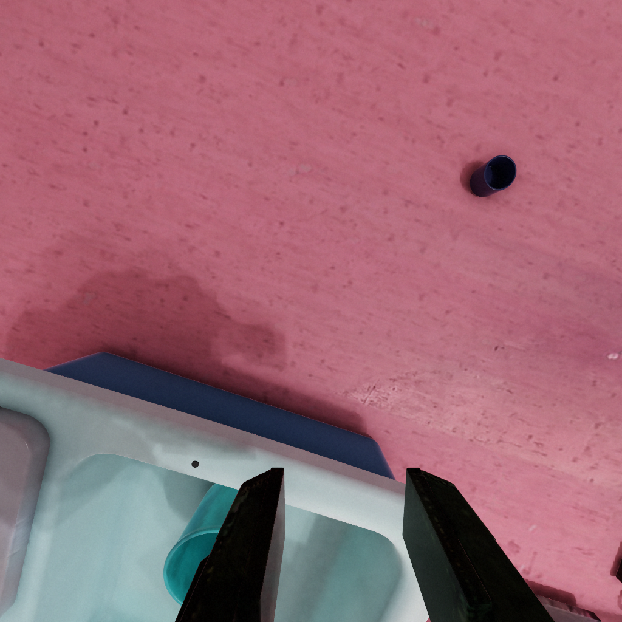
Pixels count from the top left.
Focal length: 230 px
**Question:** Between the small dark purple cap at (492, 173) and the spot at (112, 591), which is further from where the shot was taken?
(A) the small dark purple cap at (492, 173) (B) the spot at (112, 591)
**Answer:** (B)

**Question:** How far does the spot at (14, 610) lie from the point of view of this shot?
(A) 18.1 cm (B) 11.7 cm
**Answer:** (B)

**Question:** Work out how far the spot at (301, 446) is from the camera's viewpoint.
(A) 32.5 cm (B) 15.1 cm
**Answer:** (B)

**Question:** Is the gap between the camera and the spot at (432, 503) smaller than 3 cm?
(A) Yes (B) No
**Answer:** (B)

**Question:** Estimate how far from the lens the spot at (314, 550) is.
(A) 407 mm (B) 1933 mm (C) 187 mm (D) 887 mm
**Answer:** (C)

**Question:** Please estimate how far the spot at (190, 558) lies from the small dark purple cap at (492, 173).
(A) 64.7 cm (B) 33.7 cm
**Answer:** (B)

